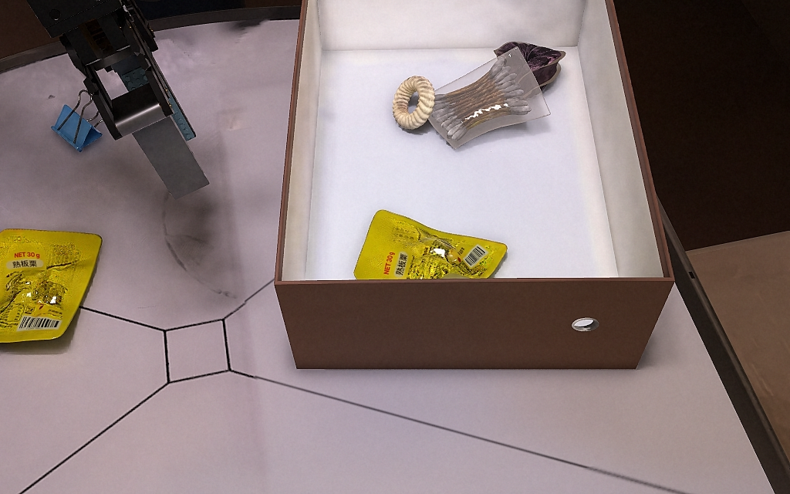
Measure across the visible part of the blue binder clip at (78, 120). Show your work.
Actual span ≈ 4.3 cm
Opposite edges: (65, 104), (95, 139)
Span in pixels = √((95 - 65)² + (139 - 104)²) = 46 px
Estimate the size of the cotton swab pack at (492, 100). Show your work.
Actual span ≈ 9.7 cm
Opposite edges: (435, 129), (536, 79)
Span in pixels = √((536 - 435)² + (129 - 79)²) = 113 px
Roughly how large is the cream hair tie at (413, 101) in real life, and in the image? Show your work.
Actual span ≈ 4.7 cm
Opposite edges: (413, 75), (413, 128)
Span in pixels = 128 - 75 = 53 px
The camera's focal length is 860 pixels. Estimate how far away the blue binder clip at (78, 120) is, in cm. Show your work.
Depth = focal length · actual span / span in pixels = 860 · 4.3 / 46 = 80.4 cm
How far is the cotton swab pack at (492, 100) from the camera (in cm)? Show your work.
Depth = focal length · actual span / span in pixels = 860 · 9.7 / 113 = 73.8 cm
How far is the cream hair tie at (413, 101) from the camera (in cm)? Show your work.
Depth = focal length · actual span / span in pixels = 860 · 4.7 / 53 = 76.3 cm
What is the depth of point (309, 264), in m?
0.677
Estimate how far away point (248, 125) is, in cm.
77.2
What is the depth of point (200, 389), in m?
0.622
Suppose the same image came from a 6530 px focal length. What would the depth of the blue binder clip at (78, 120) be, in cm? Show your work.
Depth = focal length · actual span / span in pixels = 6530 · 4.3 / 46 = 610.4 cm
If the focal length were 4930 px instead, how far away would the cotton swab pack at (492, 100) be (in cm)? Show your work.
Depth = focal length · actual span / span in pixels = 4930 · 9.7 / 113 = 423.2 cm
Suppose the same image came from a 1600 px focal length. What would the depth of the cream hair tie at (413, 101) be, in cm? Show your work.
Depth = focal length · actual span / span in pixels = 1600 · 4.7 / 53 = 141.9 cm
